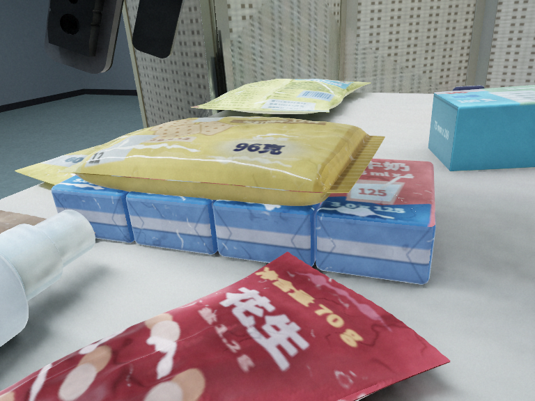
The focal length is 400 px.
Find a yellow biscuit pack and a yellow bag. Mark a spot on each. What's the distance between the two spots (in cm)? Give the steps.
Yellow biscuit pack: pixel (330, 147), depth: about 19.8 cm
Yellow bag: pixel (272, 98), depth: about 47.9 cm
Offset across the image: about 9.8 cm
Depth offset = 47.9 - 19.8 = 28.1 cm
Total distance = sqrt(offset across the image^2 + depth offset^2) = sqrt(9.8^2 + 28.1^2) = 29.8 cm
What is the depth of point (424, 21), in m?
1.130
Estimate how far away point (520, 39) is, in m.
1.145
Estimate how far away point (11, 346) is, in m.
0.153
